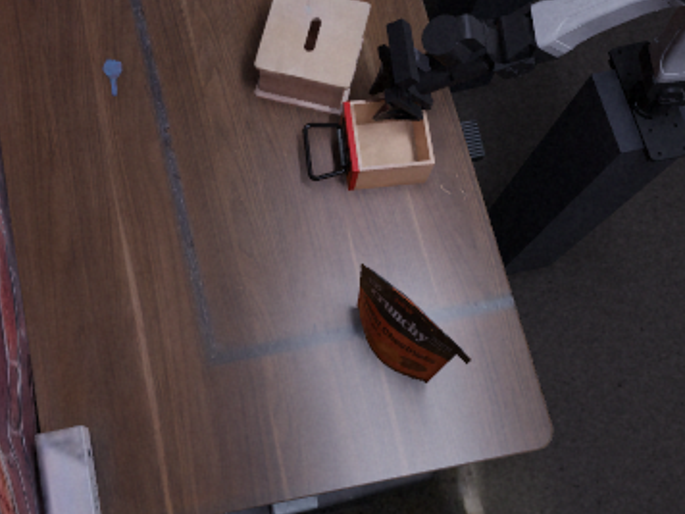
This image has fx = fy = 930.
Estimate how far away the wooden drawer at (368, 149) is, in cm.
145.8
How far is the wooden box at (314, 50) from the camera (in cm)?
143.3
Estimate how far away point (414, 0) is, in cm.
156.8
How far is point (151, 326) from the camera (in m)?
1.422
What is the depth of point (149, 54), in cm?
156.6
